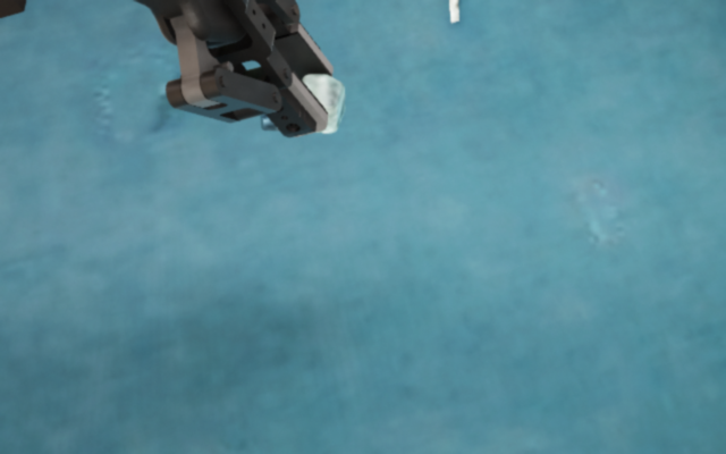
**Question:** distance camera the surface at (x=209, y=107)
**Answer:** 100.9 centimetres

**Question:** Not the pixel distance, the real one: how far is the surface at (x=225, y=9) from the surface at (x=302, y=48)?
**Answer:** 7.6 centimetres

**Question:** How far away from the viewer does the surface at (x=301, y=48) sit?
**Answer:** 107.6 centimetres

**Question:** Could you work out the distance between the surface at (x=301, y=48) and the surface at (x=245, y=74)?
**Answer:** 3.9 centimetres

